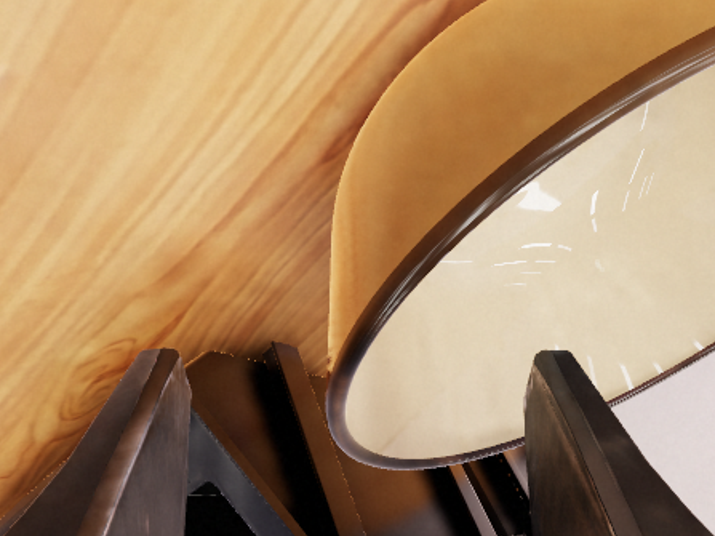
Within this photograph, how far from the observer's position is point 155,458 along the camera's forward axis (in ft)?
0.285

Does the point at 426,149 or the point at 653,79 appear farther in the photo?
the point at 426,149

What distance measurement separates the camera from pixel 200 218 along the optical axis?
0.146 metres

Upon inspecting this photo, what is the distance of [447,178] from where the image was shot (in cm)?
7.8

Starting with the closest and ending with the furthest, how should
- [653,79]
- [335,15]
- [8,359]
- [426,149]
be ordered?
1. [653,79]
2. [426,149]
3. [335,15]
4. [8,359]

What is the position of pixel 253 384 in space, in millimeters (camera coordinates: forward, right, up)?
(188, -34, -38)

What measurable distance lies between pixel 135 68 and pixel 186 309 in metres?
0.077

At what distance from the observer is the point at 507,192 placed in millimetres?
69

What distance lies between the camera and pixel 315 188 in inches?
6.00

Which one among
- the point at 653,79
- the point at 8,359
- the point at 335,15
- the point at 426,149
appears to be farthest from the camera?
the point at 8,359

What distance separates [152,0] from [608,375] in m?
0.149

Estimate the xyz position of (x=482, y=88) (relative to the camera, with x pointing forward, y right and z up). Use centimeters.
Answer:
(8.4, 1.8, 2.5)

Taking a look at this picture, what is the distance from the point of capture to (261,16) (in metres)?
0.114

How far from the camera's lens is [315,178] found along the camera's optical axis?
150mm

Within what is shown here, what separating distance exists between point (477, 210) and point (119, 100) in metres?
0.080

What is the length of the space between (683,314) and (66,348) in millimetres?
175

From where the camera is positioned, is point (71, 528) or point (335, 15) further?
point (335, 15)

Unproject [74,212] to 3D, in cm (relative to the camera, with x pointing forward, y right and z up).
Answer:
(13.0, -6.3, 1.2)

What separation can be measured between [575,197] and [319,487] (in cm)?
11.3

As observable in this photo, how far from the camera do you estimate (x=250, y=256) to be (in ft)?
0.534

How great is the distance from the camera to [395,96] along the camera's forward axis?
10.5cm

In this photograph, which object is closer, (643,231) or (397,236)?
(397,236)

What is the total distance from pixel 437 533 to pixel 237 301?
0.388ft
